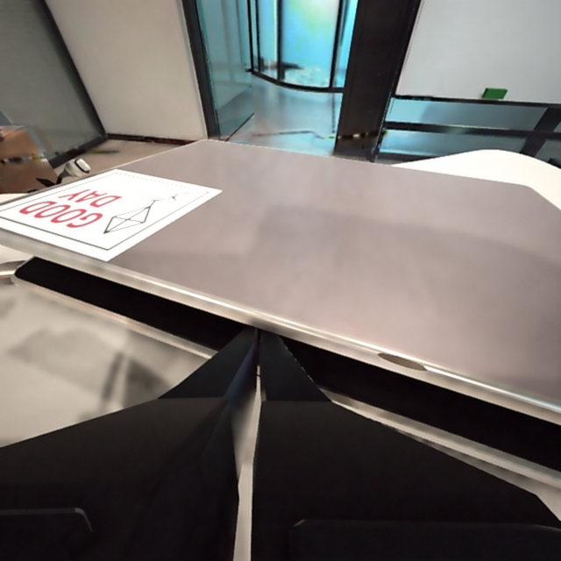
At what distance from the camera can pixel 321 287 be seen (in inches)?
3.74

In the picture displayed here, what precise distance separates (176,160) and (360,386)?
0.222 metres

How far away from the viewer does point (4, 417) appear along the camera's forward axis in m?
0.109

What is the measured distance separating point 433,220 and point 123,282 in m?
0.167

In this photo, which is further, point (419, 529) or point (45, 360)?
point (45, 360)

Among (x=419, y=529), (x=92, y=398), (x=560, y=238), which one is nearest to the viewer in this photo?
(x=419, y=529)

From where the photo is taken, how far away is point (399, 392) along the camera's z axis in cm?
10.2

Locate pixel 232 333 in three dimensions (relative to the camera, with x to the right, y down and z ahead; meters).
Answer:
(-0.023, 0.026, 0.120)

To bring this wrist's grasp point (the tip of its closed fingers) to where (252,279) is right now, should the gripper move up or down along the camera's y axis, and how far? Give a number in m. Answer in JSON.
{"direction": "up", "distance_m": 0.024}

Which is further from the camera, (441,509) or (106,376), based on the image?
(106,376)

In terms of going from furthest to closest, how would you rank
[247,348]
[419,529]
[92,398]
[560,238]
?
[560,238] > [92,398] > [247,348] > [419,529]

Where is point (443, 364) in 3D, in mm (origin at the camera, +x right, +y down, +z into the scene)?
(48, 25, 72)

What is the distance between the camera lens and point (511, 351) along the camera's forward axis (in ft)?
0.252

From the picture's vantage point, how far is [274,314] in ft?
0.274

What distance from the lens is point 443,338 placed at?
0.079 meters

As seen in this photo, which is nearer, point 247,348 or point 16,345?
point 247,348

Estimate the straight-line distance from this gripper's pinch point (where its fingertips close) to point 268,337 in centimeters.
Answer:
1.5

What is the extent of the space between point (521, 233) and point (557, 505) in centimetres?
12.6

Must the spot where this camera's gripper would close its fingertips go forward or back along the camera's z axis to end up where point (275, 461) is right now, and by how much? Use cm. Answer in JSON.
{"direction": "back", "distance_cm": 6.7}

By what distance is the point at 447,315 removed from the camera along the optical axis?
0.088 m

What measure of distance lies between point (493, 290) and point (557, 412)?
0.049 m

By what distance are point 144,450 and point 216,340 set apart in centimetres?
9.0

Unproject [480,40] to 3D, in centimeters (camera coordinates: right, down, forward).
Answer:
(101.8, -121.9, 124.7)

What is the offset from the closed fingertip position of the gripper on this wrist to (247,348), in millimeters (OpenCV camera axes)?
(-2, -3, -23)

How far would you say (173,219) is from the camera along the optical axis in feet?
0.429

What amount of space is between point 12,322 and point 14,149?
1335 mm

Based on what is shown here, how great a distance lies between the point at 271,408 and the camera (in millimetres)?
45
